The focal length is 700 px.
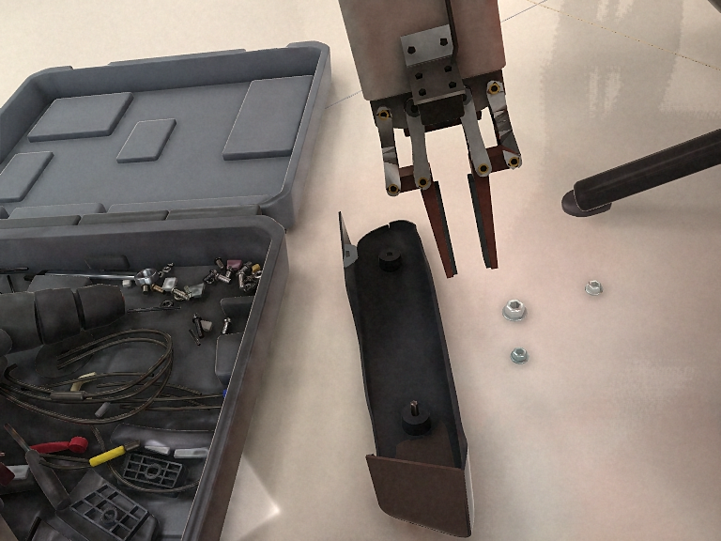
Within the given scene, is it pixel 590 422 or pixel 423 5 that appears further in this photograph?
pixel 590 422

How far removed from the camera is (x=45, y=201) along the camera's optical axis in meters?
0.758

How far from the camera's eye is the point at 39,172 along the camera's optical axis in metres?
0.798

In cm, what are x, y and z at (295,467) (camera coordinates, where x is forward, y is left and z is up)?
(48.1, 4.5, -13.6)

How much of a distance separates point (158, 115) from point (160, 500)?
1.734 ft

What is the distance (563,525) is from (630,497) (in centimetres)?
4.6

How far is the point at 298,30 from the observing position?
983 mm

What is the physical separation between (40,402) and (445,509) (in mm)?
343

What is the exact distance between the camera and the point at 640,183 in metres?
0.580

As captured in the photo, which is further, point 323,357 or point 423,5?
point 323,357

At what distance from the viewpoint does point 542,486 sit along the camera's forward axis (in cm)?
44.3

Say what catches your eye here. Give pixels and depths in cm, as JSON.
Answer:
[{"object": "silver ring wrench", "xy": [143, 277], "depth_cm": 63.7}, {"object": "dark plastic bracket", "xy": [105, 512], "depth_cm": 45.8}, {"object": "black cordless drill", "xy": [23, 314], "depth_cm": 54.1}, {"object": "black cables", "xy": [58, 394], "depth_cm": 50.8}, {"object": "black side cover", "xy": [389, 327], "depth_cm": 55.4}]

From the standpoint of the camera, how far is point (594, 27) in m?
0.857

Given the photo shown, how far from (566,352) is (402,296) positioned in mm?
139

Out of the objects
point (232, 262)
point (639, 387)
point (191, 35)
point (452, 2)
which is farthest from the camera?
point (191, 35)

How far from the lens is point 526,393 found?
49.5cm

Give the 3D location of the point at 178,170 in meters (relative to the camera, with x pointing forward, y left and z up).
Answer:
(0.761, 0.198, 0.109)

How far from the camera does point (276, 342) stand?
56.6 centimetres
